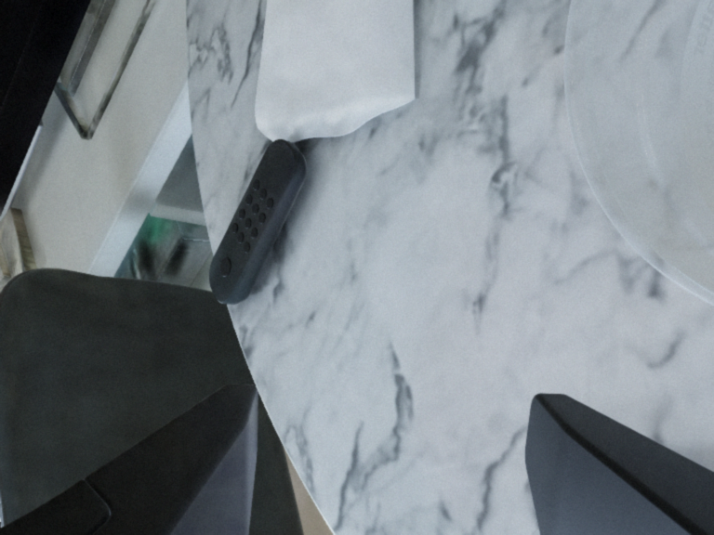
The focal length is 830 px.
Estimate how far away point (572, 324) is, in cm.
33.2
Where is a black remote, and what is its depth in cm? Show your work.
Pixel: (255, 242)
Edge pixels: (218, 301), (295, 144)
Size in the image = sqrt((295 - 218)^2 + (301 - 144)^2) = 175 px
Physical size ≈ 11.0 cm
Distance = focal length * physical size / size in the image = 830 * 11.0 / 175 = 52.2 cm
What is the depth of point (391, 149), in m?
0.432
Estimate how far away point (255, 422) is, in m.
0.104
